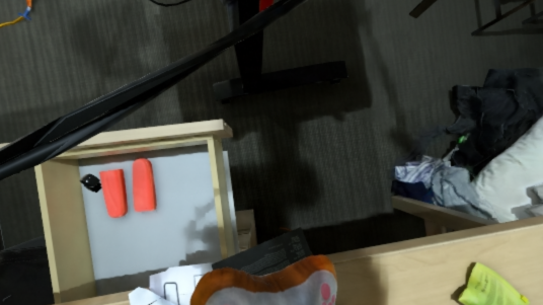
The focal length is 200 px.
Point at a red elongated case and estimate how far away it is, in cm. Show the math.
Position in the image: (147, 202)
Edge pixels: (141, 159), (145, 210)
Apparent size = √((145 - 141)² + (210 - 159)²) = 51 px
Physical size ≈ 11.4 cm
Depth = focal length × physical size / apparent size = 200 × 11.4 / 51 = 44.7 cm
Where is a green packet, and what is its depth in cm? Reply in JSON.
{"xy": [500, 298], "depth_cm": 26.8}
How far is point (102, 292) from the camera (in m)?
0.469
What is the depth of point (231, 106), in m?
1.019
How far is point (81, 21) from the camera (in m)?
0.978
